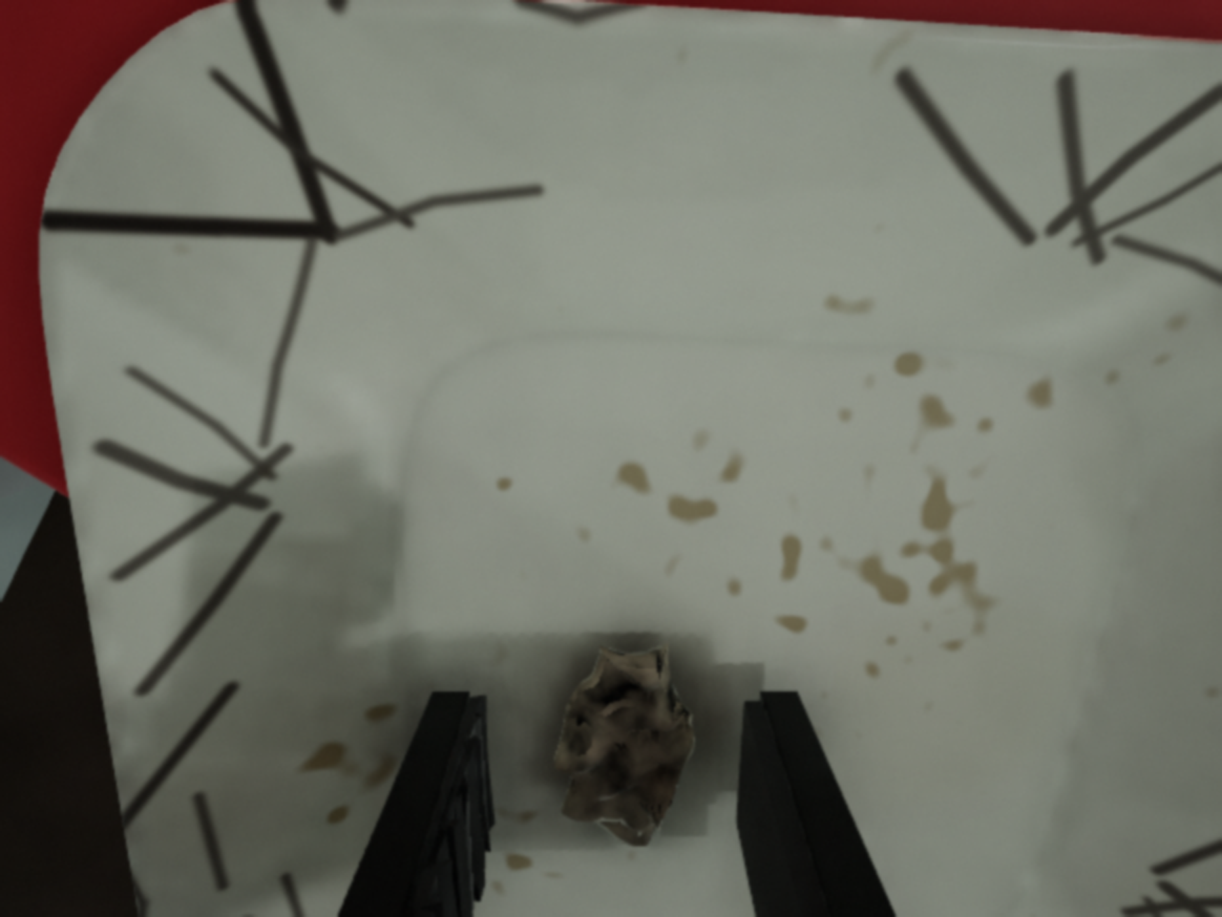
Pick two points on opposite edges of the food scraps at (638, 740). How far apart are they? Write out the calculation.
True size ≈ 2.4 cm
Edge pixels: (565, 711), (687, 760)
Size in the image = √((687 - 565)² + (760 - 711)²) = 131 px
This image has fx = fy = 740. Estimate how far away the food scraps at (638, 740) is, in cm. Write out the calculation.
Distance = focal length · true size / size in the image = 740 · 2.4 / 131 = 13.6 cm
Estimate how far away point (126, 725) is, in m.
0.12
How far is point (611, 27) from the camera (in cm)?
8.8
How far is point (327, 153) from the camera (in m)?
0.10
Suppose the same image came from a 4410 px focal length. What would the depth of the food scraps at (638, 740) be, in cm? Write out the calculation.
Distance = focal length · true size / size in the image = 4410 · 2.4 / 131 = 80.8 cm
